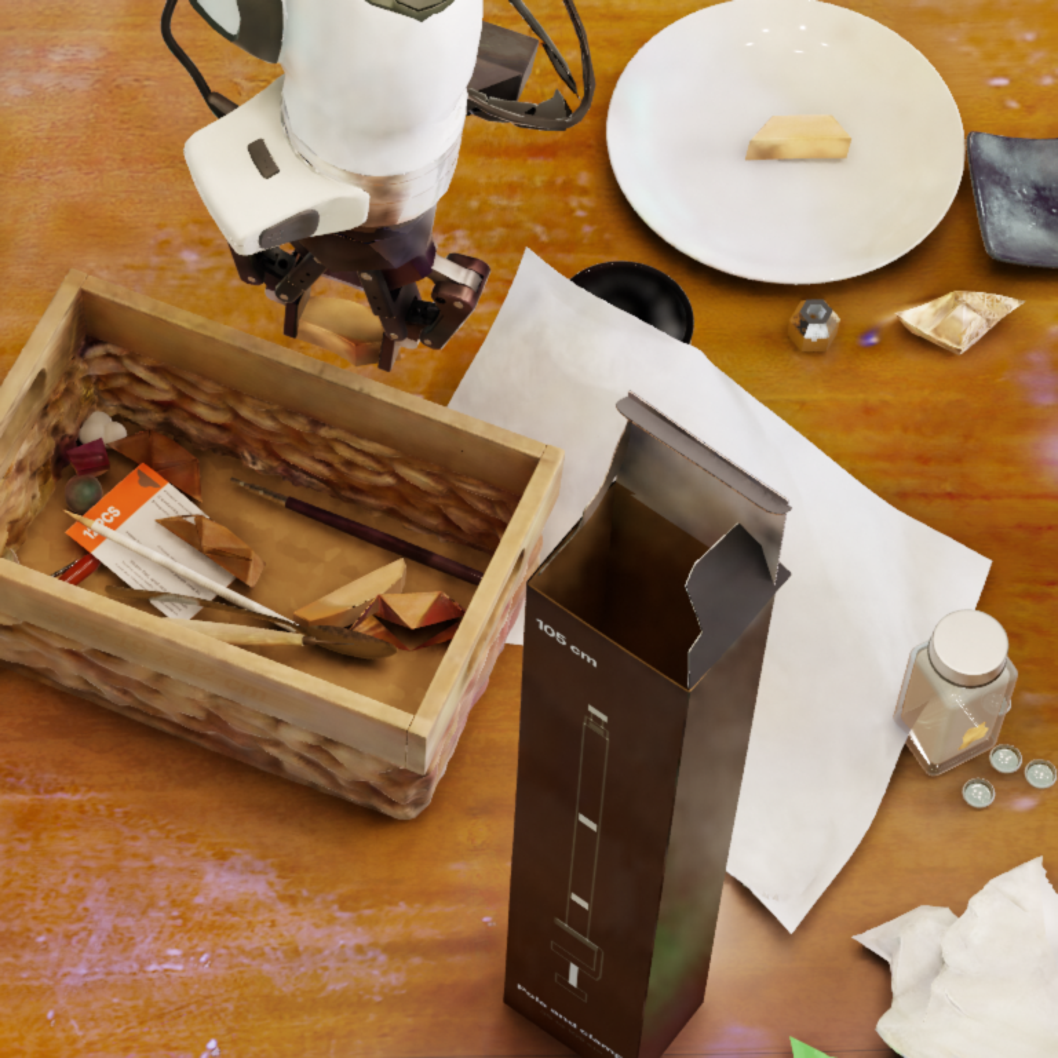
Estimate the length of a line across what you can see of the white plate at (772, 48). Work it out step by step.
Physical size ≈ 22.0 cm
Edges: (606, 141), (963, 141)
Size in the image = 963 - 606 = 357 px
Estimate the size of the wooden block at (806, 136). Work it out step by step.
Physical size ≈ 6.0 cm
Edges: (752, 138), (849, 135)
Size in the image = √((849 - 752)² + (138 - 135)²) = 97 px
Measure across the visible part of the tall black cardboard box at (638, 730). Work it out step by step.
Physical size ≈ 11.0 cm
Edges: (520, 706), (746, 752)
Size in the image = √((746 - 520)² + (752 - 706)²) = 231 px
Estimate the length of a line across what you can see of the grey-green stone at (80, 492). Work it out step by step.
Physical size ≈ 2.3 cm
Edges: (67, 506), (96, 478)
Size in the image = √((96 - 67)² + (506 - 478)²) = 40 px
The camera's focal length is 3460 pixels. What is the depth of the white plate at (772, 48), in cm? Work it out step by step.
Distance from the camera = focal length × physical size / size in the image = 3460 × 22.0 / 357 = 213.2 cm
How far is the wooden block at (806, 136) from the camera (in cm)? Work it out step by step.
Distance from the camera = focal length × physical size / size in the image = 3460 × 6.0 / 97 = 214.0 cm
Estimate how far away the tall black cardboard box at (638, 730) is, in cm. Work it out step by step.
Distance from the camera = focal length × physical size / size in the image = 3460 × 11.0 / 231 = 164.8 cm
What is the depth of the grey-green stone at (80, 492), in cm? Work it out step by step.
Distance from the camera = focal length × physical size / size in the image = 3460 × 2.3 / 40 = 198.9 cm
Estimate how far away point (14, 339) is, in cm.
204.9
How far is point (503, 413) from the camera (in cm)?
196.2
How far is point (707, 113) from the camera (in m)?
2.149
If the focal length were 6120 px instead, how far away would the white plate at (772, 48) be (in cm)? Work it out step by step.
Distance from the camera = focal length × physical size / size in the image = 6120 × 22.0 / 357 = 377.1 cm
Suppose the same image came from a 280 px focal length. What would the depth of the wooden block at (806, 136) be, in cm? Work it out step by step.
Distance from the camera = focal length × physical size / size in the image = 280 × 6.0 / 97 = 17.3 cm
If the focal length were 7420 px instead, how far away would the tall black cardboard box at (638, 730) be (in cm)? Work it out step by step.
Distance from the camera = focal length × physical size / size in the image = 7420 × 11.0 / 231 = 353.3 cm
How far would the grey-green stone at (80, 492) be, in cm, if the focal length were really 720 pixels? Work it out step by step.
Distance from the camera = focal length × physical size / size in the image = 720 × 2.3 / 40 = 41.4 cm
